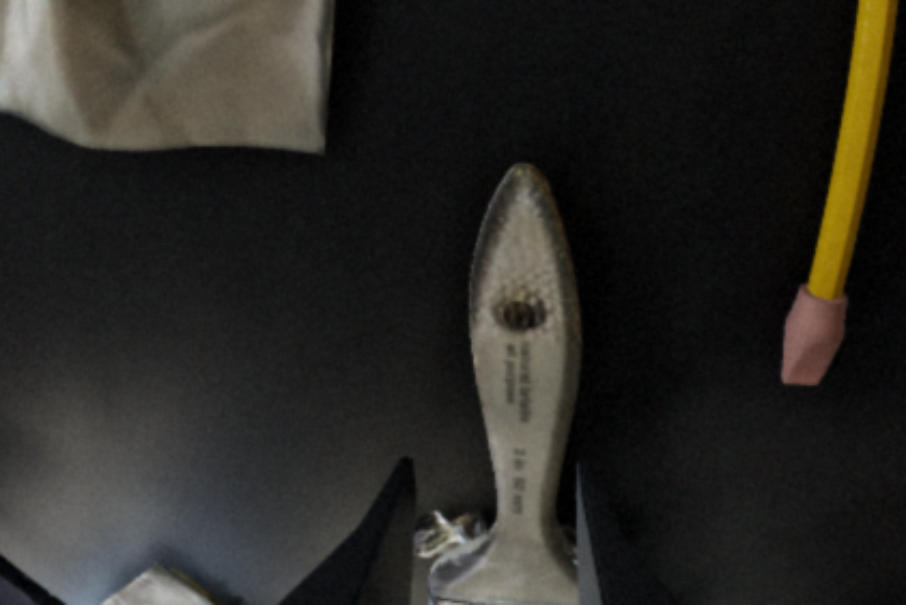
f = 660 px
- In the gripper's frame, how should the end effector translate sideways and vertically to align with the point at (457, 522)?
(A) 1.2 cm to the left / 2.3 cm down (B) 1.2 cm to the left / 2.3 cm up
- (A)
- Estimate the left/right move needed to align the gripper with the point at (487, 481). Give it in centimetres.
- 0.3 cm to the left.
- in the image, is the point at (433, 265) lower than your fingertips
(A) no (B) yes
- (A)
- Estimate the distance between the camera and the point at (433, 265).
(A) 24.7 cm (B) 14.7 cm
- (B)
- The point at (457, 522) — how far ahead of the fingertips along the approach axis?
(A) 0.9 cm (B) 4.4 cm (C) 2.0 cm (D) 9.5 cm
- (A)
